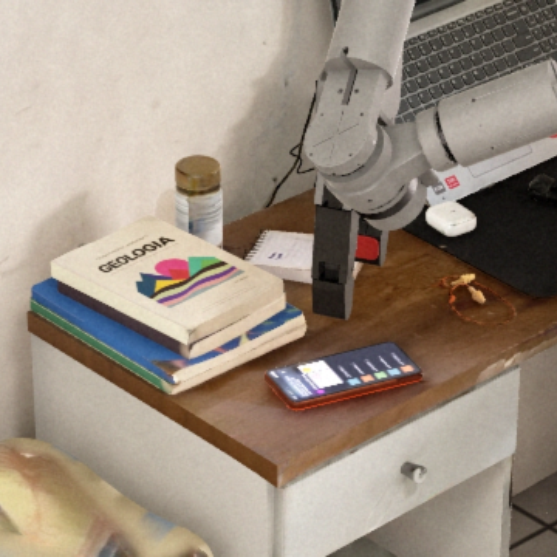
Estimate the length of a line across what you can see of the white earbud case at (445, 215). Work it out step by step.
Real span ≈ 5.9 cm
Opposite edges: (431, 206), (470, 231)
Span in the image = sqrt((470 - 431)^2 + (231 - 206)^2) = 46 px
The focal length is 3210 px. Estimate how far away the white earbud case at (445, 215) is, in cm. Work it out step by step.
Depth = focal length * real span / span in the image = 3210 * 5.9 / 46 = 411.7 cm
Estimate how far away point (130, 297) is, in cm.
368.2
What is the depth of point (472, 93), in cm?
323.2
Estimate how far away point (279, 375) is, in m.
3.636
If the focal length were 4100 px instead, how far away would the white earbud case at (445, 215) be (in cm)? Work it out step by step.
Depth = focal length * real span / span in the image = 4100 * 5.9 / 46 = 525.9 cm
